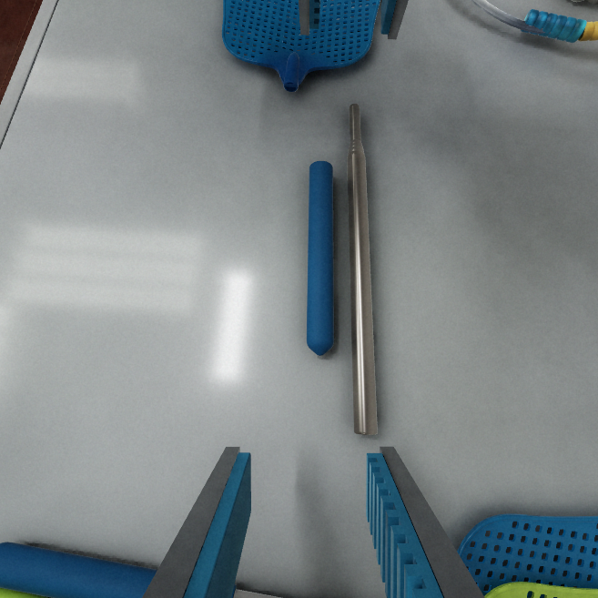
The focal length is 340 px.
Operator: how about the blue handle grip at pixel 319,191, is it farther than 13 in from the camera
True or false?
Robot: false
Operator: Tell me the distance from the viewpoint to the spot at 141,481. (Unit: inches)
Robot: Estimated at 5.7 in.
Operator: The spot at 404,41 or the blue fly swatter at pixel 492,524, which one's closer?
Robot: The blue fly swatter at pixel 492,524, I think.
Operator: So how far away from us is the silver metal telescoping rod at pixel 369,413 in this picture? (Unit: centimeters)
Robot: Roughly 13.9 cm.
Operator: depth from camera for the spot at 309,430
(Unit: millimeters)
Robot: Estimated at 147 mm.
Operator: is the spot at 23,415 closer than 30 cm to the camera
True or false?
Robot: true
